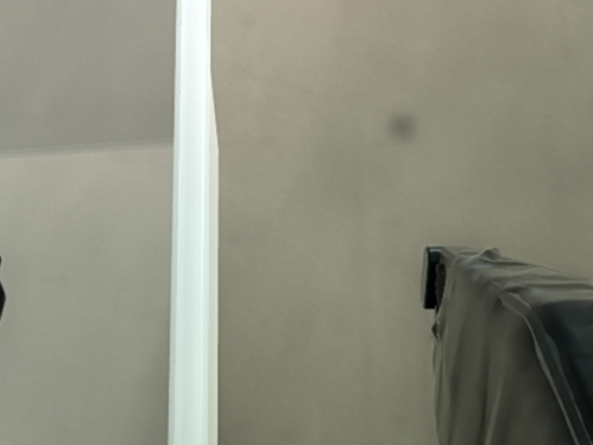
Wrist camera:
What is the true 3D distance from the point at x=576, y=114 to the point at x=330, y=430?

5 cm.

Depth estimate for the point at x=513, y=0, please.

14 cm.

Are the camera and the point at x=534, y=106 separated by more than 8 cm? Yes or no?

Yes.

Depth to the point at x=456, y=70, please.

14 cm.

